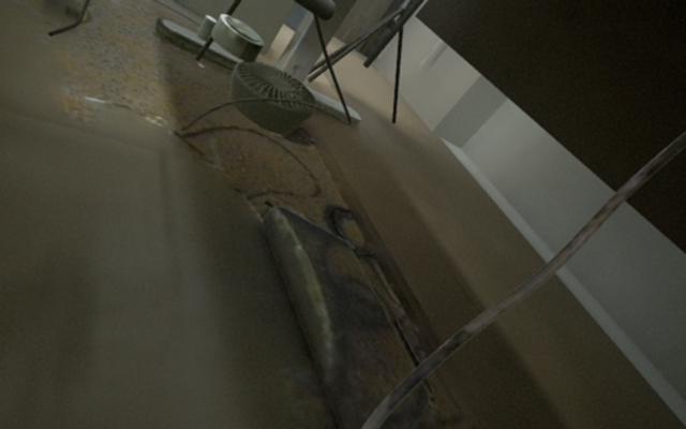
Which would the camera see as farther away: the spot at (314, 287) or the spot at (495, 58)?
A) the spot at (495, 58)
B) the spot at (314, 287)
A
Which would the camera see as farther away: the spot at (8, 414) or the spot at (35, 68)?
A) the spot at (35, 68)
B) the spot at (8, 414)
A
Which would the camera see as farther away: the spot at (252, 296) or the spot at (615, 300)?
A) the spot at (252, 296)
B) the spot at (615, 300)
B
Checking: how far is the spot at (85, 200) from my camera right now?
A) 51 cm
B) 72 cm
A
